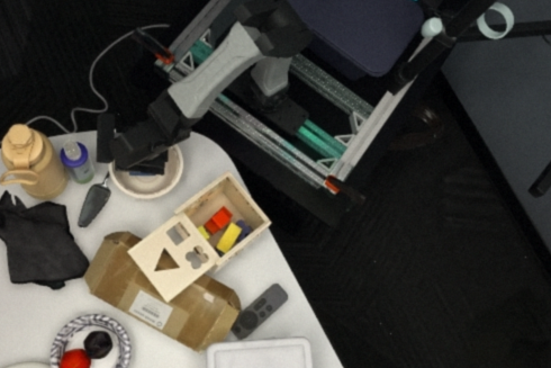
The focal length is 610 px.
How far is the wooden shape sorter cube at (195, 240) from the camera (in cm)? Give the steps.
Real span ≈ 25.6 cm
Endpoints: (148, 279), (250, 196)
Span in pixels = sqrt((250 - 148)^2 + (279 - 196)^2) = 132 px
Distance from the camera = focal length * real span / span in pixels = 610 * 25.6 / 132 = 118.3 cm
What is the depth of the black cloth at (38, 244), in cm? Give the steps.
Real span ≈ 20.8 cm
Endpoints: (19, 199), (57, 289)
Span in pixels = sqrt((57 - 19)^2 + (289 - 199)^2) = 98 px
Distance from the camera = focal length * real span / span in pixels = 610 * 20.8 / 98 = 129.5 cm
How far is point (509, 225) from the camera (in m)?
2.317
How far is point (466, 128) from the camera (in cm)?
235.9
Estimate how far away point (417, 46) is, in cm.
157.0
